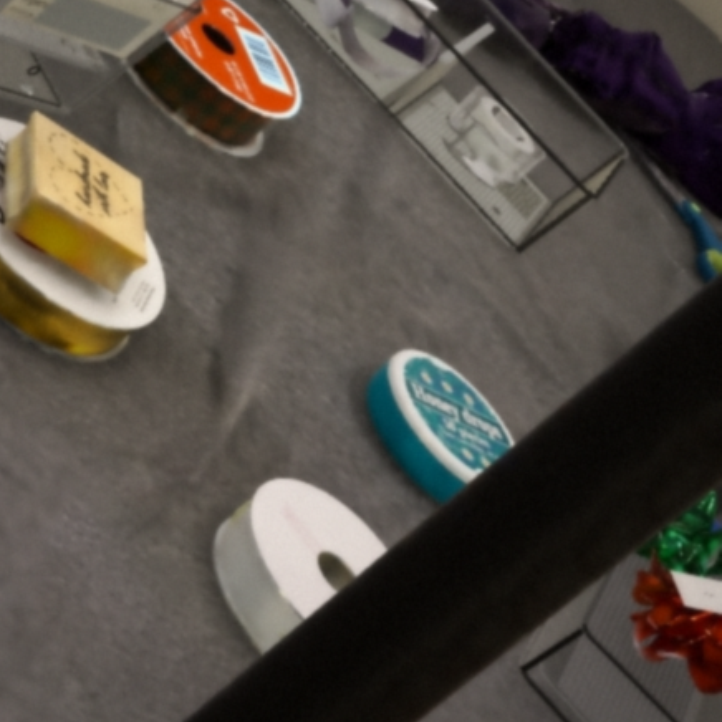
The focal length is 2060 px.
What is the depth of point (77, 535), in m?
0.663
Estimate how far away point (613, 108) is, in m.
1.421
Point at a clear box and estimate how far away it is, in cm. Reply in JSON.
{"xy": [72, 47], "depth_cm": 80.6}
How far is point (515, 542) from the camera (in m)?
0.293
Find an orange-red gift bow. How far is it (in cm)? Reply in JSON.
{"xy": [673, 616], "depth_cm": 86.7}
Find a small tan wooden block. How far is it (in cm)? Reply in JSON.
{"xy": [106, 219], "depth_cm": 71.8}
